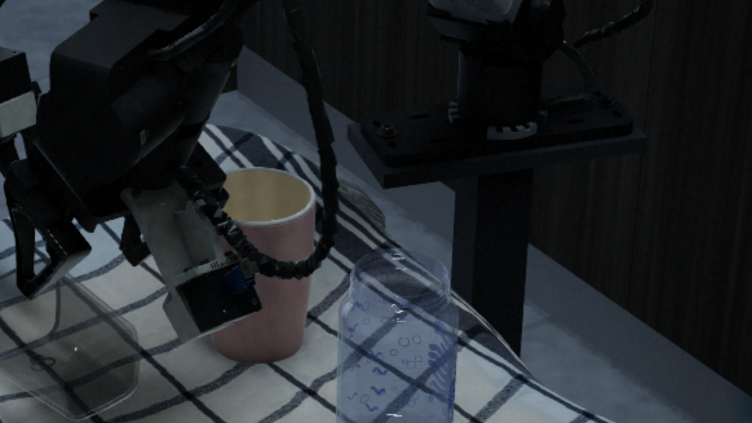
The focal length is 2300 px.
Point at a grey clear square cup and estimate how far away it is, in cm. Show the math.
Pixel: (94, 351)
Edge pixels: (24, 389), (89, 289)
Apparent size = sqrt((89 - 24)^2 + (389 - 289)^2) = 119 px
Actual size: about 7.3 cm
Distance from the camera = focal length * actual size / apparent size = 2300 * 7.3 / 119 = 141.1 cm
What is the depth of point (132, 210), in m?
1.27
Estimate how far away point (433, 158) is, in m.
1.69
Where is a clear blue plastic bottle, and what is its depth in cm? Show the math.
Pixel: (402, 287)
Edge pixels: (337, 358), (455, 363)
Apparent size = sqrt((455 - 337)^2 + (363 - 358)^2) = 118 px
Actual size: about 7.0 cm
Distance from the camera = focal length * actual size / apparent size = 2300 * 7.0 / 118 = 136.4 cm
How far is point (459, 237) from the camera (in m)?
1.79
